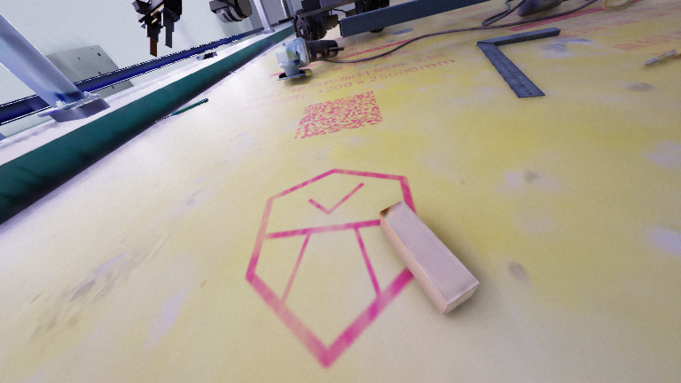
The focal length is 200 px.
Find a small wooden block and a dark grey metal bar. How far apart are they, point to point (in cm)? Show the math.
Small wooden block: at (403, 226), depth ≈ 13.0 cm
Dark grey metal bar: at (348, 27), depth ≈ 41.0 cm
Difference in the image plane ≈ 36.6 cm
Depth difference = 41.0 - 13.0 = 28.0 cm
Distance = sqrt(difference in the image plane^2 + depth difference^2) = sqrt(36.6^2 + 28.0^2) = 46.1 cm
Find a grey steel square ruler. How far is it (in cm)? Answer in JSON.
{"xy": [499, 61], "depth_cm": 34.8}
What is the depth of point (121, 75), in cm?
65.4
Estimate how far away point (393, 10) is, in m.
0.40
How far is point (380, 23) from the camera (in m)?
0.41
